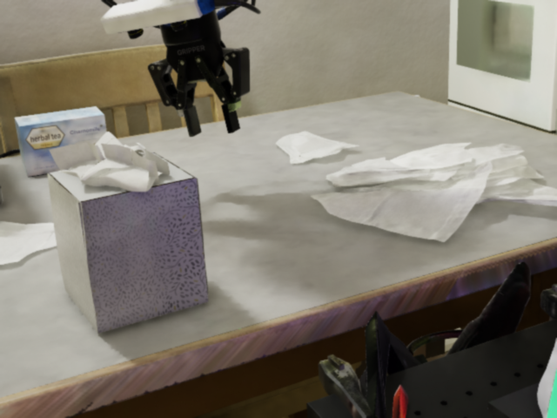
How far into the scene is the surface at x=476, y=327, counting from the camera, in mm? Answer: Estimated at 725 mm.
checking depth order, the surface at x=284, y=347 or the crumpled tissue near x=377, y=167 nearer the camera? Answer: The surface at x=284, y=347, by the look of it.
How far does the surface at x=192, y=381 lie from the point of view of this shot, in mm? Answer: Roughly 776 mm from the viewpoint.
